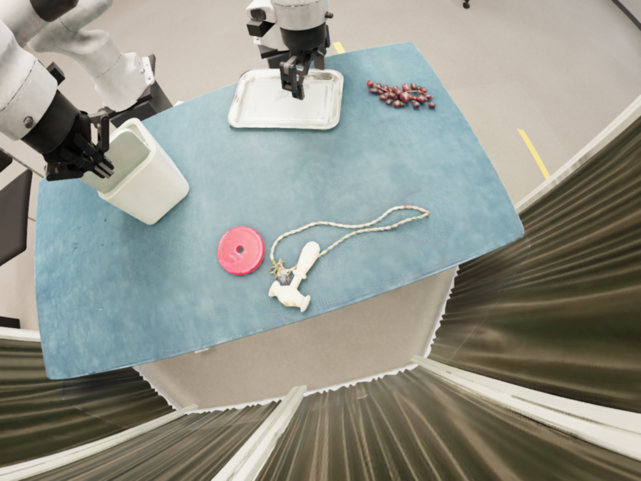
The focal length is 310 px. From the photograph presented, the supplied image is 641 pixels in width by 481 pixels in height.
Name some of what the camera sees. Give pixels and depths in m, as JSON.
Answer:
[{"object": "cream toy hammer", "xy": [288, 297], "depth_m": 0.536}, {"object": "cord", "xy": [281, 273], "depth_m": 0.579}, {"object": "red disc", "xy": [234, 243], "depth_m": 0.594}]

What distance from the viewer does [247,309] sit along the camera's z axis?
0.57 m

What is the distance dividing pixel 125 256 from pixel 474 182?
31.14 inches

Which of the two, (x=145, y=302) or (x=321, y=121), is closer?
(x=145, y=302)

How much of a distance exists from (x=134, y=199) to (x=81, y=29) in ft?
1.72

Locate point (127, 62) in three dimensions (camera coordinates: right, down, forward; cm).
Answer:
(-52.8, -48.7, 64.8)

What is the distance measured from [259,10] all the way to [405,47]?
0.52 meters

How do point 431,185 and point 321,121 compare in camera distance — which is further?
point 321,121

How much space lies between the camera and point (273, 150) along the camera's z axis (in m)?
0.66

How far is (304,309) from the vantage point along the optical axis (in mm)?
541

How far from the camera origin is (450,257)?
22.70 inches

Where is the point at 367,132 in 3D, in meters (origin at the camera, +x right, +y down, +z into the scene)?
(0.104, -0.239, 0.663)

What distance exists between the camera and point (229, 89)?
0.72 m

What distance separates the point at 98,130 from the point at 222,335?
41.6 cm

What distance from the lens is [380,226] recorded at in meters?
0.60

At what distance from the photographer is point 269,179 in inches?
25.28

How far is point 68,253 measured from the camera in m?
0.63

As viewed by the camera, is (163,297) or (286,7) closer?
(286,7)
